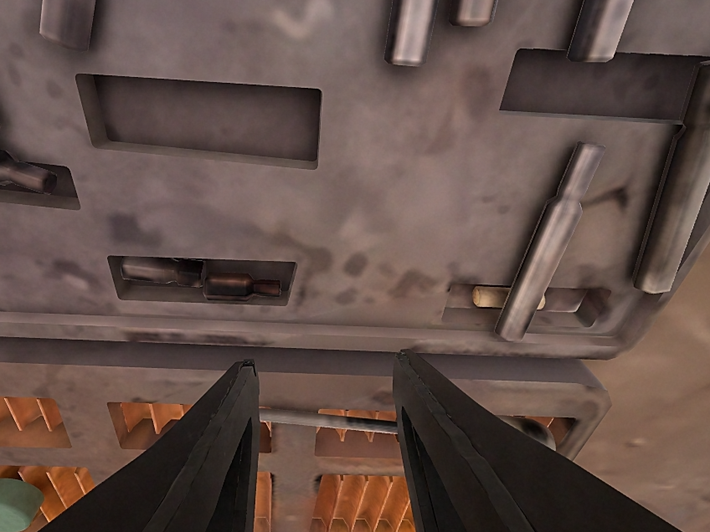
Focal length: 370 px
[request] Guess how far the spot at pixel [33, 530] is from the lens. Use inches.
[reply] Around 7.6 in
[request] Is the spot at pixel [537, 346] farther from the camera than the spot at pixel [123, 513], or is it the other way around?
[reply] The spot at pixel [537, 346]
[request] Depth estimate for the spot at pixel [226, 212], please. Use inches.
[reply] Around 4.7 in
